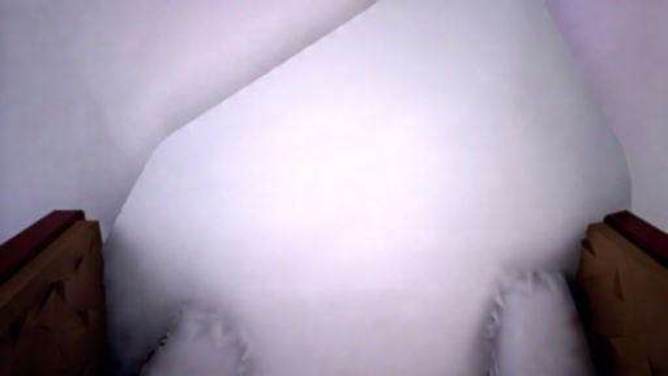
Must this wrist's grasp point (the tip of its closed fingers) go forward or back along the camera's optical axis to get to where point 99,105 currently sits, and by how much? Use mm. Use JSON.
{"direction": "forward", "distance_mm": 21}

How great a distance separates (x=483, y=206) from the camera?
0.06m

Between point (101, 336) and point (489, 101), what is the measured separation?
49 mm

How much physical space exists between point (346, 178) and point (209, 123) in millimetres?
16

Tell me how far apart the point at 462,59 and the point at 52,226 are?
0.05m

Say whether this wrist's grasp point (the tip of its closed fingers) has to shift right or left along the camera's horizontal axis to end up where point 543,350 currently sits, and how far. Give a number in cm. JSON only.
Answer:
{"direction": "right", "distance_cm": 2.0}

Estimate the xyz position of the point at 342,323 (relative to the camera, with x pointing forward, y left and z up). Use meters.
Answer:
(0.064, -0.001, -0.015)

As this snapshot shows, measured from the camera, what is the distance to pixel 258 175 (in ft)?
0.20

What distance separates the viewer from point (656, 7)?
0.296 feet

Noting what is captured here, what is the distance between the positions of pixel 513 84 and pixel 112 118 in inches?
2.41

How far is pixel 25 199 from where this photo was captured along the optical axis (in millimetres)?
92

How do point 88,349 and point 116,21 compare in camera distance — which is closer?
point 88,349

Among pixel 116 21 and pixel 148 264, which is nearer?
pixel 148 264

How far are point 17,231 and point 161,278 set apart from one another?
0.04m

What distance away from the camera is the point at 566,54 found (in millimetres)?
61

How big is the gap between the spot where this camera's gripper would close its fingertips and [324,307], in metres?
0.007

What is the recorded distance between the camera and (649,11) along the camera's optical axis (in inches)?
3.54

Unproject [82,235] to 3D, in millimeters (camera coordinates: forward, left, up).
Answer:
(62, 26, -5)

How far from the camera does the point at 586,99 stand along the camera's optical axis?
6.2 centimetres

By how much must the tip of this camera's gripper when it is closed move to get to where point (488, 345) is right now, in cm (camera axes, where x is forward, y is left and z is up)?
(-0.6, -1.6, -0.4)

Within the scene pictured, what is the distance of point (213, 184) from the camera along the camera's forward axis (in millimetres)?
62

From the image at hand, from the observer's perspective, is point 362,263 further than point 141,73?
No

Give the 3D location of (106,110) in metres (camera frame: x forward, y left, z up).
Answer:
(0.091, 0.035, 0.012)

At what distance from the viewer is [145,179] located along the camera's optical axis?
64 mm
